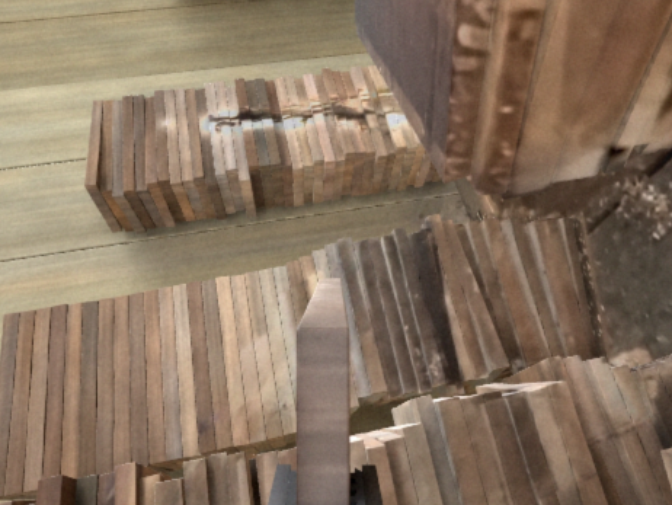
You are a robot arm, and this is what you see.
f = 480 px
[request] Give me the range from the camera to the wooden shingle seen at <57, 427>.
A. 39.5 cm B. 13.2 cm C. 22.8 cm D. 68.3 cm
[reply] A
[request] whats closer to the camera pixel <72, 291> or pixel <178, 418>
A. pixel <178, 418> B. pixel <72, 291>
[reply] A
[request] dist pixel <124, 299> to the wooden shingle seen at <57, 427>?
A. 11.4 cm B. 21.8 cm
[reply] A
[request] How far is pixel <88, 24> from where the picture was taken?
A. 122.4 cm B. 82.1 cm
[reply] B
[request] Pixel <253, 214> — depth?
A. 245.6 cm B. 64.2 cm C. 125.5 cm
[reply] B
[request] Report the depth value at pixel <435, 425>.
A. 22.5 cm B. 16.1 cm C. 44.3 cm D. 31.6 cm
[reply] D
